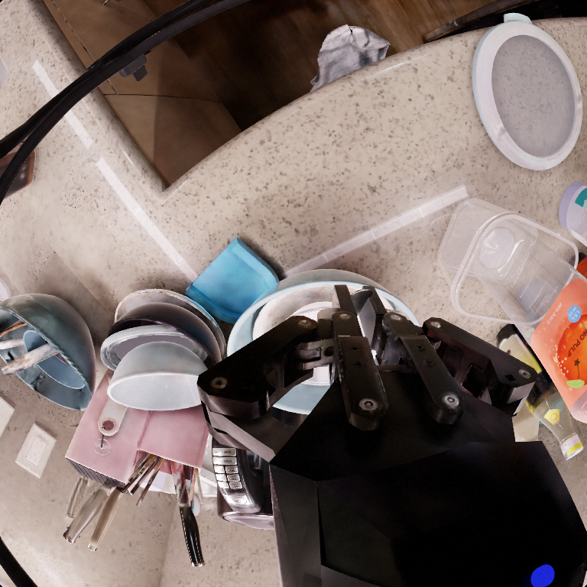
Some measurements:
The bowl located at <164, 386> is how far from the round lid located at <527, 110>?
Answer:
Best guess: 606 mm.
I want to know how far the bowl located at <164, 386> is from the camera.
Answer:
387 mm from the camera.
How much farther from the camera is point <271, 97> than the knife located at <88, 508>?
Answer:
Approximately 675 mm.
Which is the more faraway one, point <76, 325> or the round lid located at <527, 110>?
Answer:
Point <76, 325> is further.
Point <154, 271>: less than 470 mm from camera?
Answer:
yes
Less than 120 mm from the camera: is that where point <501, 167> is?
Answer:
no
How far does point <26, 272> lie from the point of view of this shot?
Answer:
357 mm.
